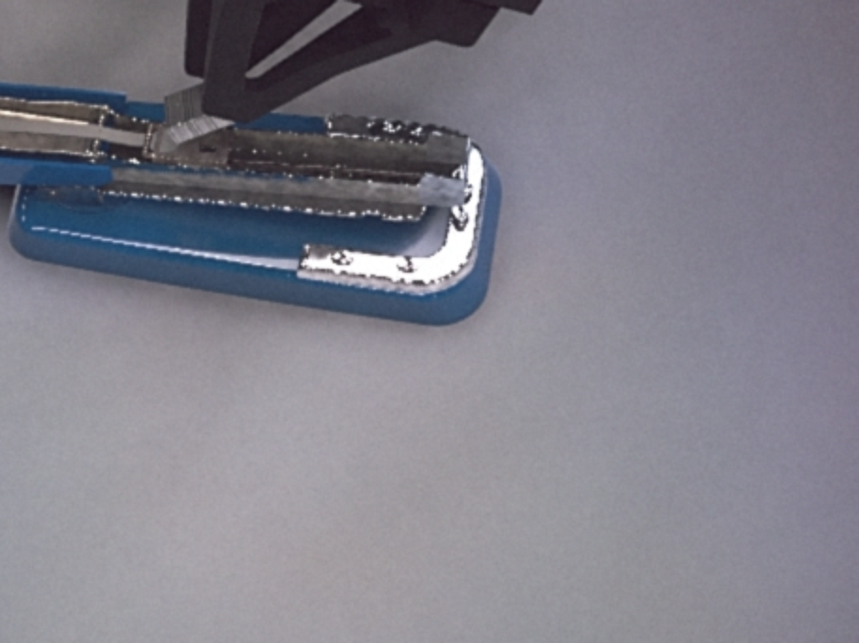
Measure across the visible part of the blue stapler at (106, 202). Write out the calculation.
Physical size ≈ 5.1 cm
Edges: (97, 272), (123, 92)
Size in the image = √((123 − 97)² + (272 − 92)²) = 182 px
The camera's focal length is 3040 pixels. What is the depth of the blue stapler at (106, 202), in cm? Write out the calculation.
Distance from the camera = focal length × physical size / size in the image = 3040 × 5.1 / 182 = 85.2 cm
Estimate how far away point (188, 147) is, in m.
0.84
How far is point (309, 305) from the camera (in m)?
0.85
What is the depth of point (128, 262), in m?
0.85
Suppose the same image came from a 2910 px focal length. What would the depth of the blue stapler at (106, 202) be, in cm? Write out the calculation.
Distance from the camera = focal length × physical size / size in the image = 2910 × 5.1 / 182 = 81.5 cm
